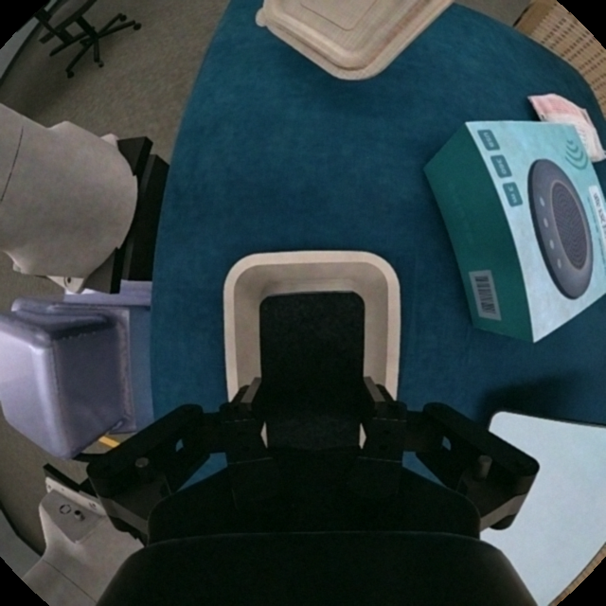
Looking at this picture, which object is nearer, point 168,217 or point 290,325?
point 290,325

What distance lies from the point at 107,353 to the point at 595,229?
2.075 ft

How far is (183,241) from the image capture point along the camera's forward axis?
0.772ft

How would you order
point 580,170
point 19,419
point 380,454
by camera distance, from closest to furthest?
1. point 380,454
2. point 580,170
3. point 19,419

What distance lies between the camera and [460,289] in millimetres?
228

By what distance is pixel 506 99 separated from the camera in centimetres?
21.2

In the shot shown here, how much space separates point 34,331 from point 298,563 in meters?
0.405

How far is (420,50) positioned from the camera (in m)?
0.213

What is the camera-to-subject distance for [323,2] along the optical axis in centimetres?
10.7

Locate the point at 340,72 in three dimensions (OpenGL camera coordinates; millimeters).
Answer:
(27, 165, -144)

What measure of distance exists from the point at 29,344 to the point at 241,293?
0.311 meters

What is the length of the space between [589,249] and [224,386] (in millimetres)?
355

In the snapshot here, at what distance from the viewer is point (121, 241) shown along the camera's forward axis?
22.6 centimetres

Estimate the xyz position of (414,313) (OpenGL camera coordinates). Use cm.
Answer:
(10.0, -1.0, -23.1)

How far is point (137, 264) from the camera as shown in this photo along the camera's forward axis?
254 millimetres

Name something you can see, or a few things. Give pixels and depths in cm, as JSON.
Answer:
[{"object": "teal box", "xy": [529, 252], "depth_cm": 13.8}, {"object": "dark eraser", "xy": [330, 365], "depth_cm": 13.6}]

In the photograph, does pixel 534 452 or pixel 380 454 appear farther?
pixel 534 452

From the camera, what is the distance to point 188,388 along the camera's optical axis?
24.2 cm
